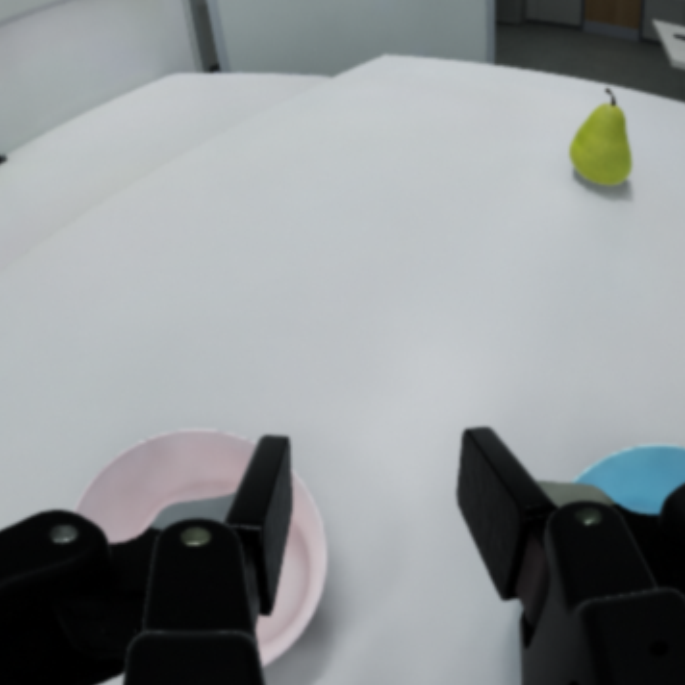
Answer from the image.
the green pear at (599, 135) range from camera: 33.6 cm
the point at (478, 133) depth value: 48.4 cm
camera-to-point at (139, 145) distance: 59.5 cm
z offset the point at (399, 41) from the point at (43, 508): 91.3 cm
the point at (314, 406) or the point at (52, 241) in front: The point at (314, 406)
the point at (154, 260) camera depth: 37.2 cm
